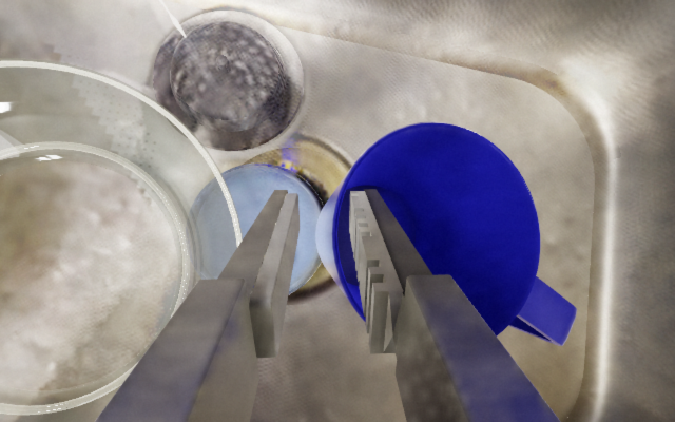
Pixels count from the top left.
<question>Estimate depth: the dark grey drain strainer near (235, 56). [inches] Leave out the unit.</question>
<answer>6.6</answer>
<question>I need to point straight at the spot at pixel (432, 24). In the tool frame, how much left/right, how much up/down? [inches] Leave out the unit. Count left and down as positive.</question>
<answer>[-2.8, -2.7]</answer>
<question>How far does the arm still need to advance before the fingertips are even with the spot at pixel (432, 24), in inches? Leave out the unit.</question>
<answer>5.6</answer>
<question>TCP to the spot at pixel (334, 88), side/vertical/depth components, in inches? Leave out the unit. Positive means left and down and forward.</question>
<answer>[-0.3, -1.2, 5.1]</answer>
